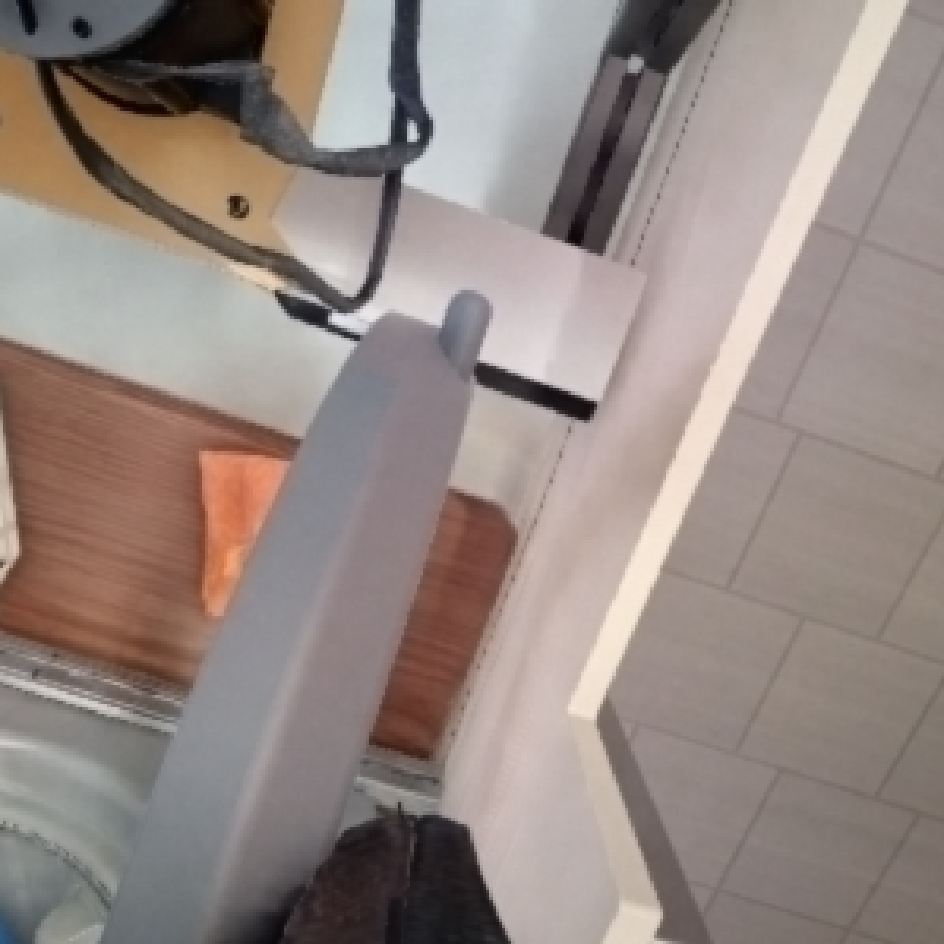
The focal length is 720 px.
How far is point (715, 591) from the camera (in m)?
1.332
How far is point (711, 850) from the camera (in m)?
1.488
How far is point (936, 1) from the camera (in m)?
1.070
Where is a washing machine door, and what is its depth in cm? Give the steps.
Location: (269, 699)
Edge pixels: (208, 645), (378, 710)
Apparent size = √((378 − 208)² + (710 − 645)²) = 182 px
Real size ≈ 2.7 cm
Distance = focal length × real size / apparent size = 720 × 2.7 / 182 = 10.7 cm
